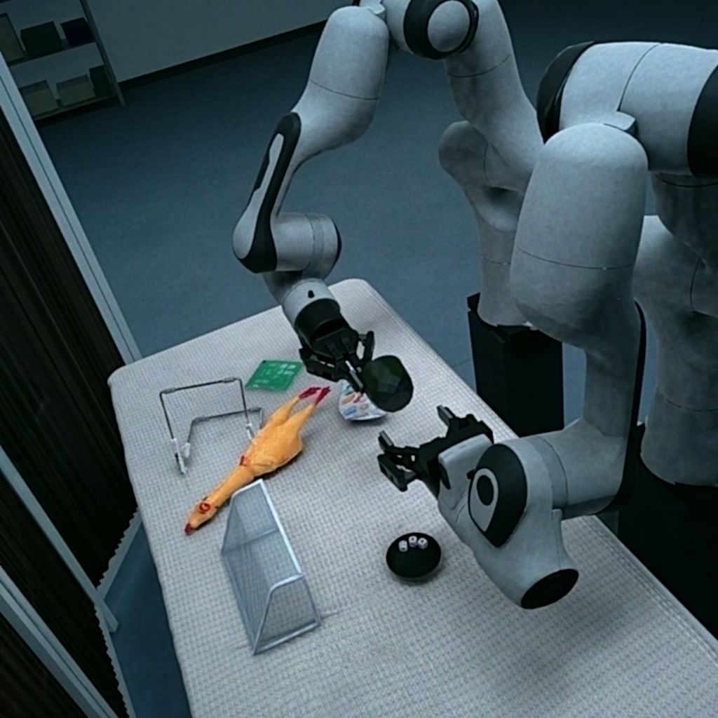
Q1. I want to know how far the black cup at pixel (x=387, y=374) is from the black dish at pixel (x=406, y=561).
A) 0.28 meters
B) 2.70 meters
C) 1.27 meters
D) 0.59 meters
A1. A)

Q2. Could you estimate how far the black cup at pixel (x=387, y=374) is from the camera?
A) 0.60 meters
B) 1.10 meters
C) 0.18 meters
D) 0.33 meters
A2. B)

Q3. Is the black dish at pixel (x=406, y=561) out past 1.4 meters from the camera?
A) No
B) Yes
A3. A)

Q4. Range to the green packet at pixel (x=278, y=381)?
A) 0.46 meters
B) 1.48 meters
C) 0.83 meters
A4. B)

